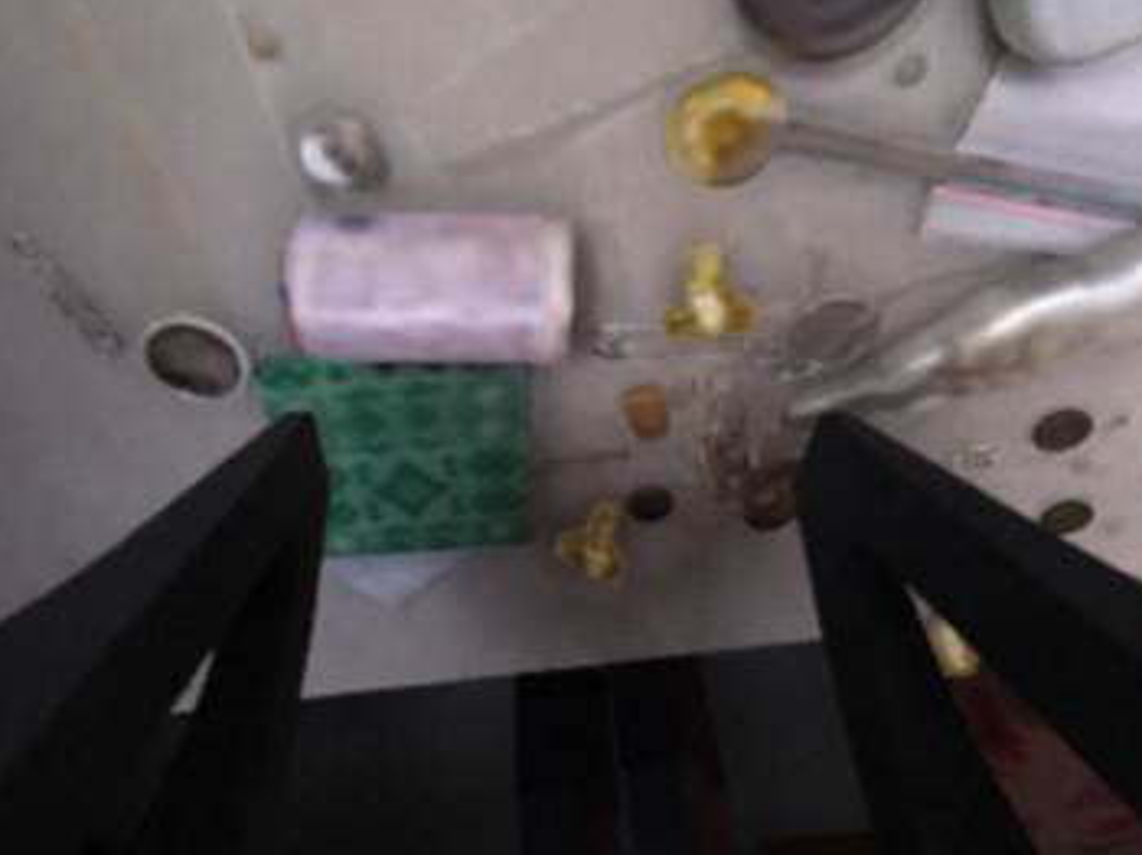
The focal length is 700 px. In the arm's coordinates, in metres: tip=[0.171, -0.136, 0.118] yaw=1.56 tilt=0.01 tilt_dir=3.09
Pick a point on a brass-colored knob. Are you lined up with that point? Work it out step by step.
Brass-colored knob: pixel (601, 562)
Going straight down, the gripper lands at: (550, 295)
Offset right in the image ≈ 0.017 m
Offset up in the image ≈ -0.085 m
Image right, in the arm's axes = (cos(yaw), sin(yaw)) = (cos(1.56), sin(1.56)) = (0.011, 1.000)
Image up, in the arm's axes = (-sin(yaw), cos(yaw)) = (-1.000, 0.011)
Move = offset right * image right + offset up * image up = 0.017 * (0.011, 1.000) + (-0.085) * (-1.000, 0.011) = (0.085, 0.016) m
Target = tip + move = (0.171, -0.136) + (0.085, 0.016) = (0.256, -0.120) m
Length of the move = sqrt(0.085^2 + 0.016^2) = 0.086 m
Lined up (within 0.02 m)? 0.086 >= 0.02, so no
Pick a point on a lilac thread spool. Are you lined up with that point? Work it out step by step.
Lilac thread spool: pixel (383, 314)
Going straight down, the gripper lands at: (550, 295)
Offset right in the image ≈ -0.027 m
Offset up in the image ≈ -0.003 m
Image right, in the arm's axes = (cos(yaw), sin(yaw)) = (cos(1.56), sin(1.56)) = (0.011, 1.000)
Image up, in the arm's axes = (-sin(yaw), cos(yaw)) = (-1.000, 0.011)
Move = offset right * image right + offset up * image up = -0.027 * (0.011, 1.000) + (-0.003) * (-1.000, 0.011) = (0.003, -0.027) m
Target = tip + move = (0.171, -0.136) + (0.003, -0.027) = (0.174, -0.163) m
Length of the move = sqrt(0.003^2 + (-0.027)^2) = 0.027 m
Lined up (within 0.02 m)? 0.027 >= 0.02, so no
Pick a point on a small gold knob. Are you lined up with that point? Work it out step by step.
Small gold knob: pixel (729, 109)
Going straight down, the gripper lands at: (550, 295)
Offset right in the image ≈ 0.030 m
Offset up in the image ≈ 0.022 m
Image right, in the arm's axes = (cos(yaw), sin(yaw)) = (cos(1.56), sin(1.56)) = (0.011, 1.000)
Image up, in the arm's axes = (-sin(yaw), cos(yaw)) = (-1.000, 0.011)
Move = offset right * image right + offset up * image up = 0.030 * (0.011, 1.000) + 0.022 * (-1.000, 0.011) = (-0.022, 0.030) m
Target = tip + move = (0.171, -0.136) + (-0.022, 0.030) = (0.149, -0.106) m
Length of the move = sqrt((-0.022)^2 + 0.030^2) = 0.037 m
Lined up (within 0.02 m)? 0.037 >= 0.02, so no
